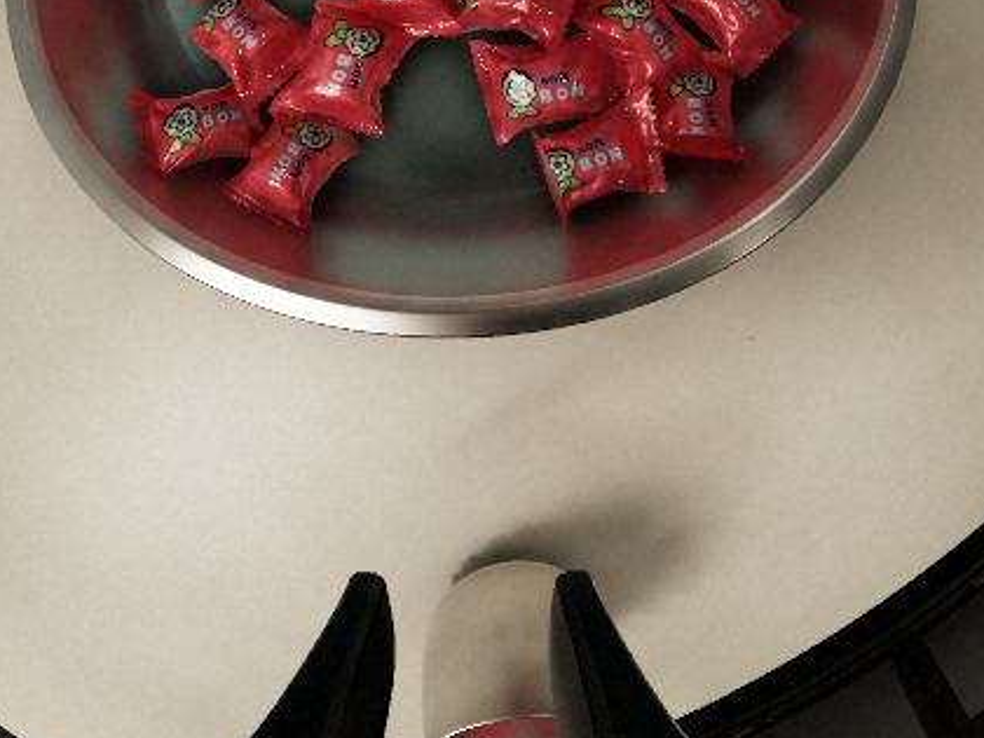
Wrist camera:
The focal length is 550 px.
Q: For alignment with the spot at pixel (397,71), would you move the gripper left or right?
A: Left.
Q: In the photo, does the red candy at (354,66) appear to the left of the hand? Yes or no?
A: Yes.
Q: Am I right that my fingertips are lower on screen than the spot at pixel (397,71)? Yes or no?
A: Yes.
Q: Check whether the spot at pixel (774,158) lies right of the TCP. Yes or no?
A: Yes.
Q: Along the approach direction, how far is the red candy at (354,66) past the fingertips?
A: 6.8 centimetres.
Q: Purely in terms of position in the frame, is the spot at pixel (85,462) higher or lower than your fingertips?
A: Higher.
